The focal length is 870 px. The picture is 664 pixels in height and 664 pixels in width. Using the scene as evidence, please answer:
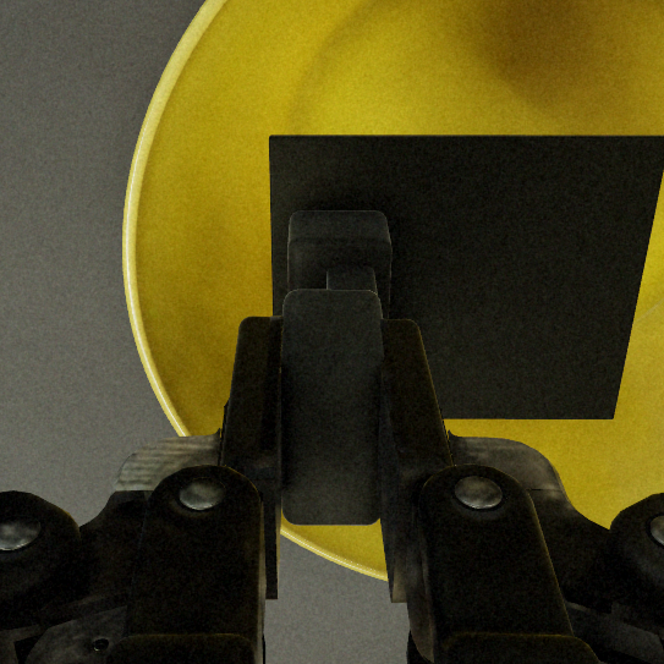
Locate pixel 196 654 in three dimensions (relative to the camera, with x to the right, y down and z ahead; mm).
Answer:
(-11, 25, 68)

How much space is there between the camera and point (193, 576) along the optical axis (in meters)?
0.080

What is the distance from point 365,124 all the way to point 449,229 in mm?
69

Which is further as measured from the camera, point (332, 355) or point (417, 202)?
point (417, 202)

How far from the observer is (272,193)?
15.9cm

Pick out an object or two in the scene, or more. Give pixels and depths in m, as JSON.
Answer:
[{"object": "dark square plate", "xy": [577, 215], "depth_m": 0.162}]

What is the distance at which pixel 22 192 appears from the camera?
0.767 ft

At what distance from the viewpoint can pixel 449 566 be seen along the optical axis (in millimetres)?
81

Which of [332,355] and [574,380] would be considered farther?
[574,380]

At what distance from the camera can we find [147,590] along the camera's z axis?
0.079 metres

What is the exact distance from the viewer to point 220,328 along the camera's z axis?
207 mm

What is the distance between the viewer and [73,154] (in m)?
0.228

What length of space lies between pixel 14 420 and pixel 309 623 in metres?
0.131

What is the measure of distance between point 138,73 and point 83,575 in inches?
6.27

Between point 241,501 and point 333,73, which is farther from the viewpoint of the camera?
point 333,73

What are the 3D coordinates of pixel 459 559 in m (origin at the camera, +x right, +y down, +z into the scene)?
(0.012, 0.021, 0.082)

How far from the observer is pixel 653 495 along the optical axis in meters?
0.091

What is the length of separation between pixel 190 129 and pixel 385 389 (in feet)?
0.273
